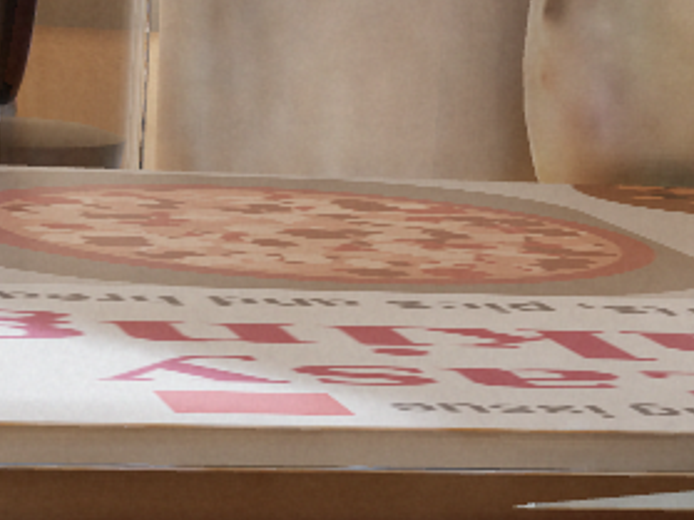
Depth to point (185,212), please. Approximately 23.9 inches
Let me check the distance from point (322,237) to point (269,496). Approximately 5.4 inches
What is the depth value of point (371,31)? Approximately 29.7 inches
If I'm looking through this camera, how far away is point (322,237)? Approximately 22.9 inches
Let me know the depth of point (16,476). Approximately 17.2 inches
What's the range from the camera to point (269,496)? Approximately 17.7 inches
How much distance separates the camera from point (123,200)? Approximately 24.4 inches
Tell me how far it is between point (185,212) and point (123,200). Approximately 0.7 inches
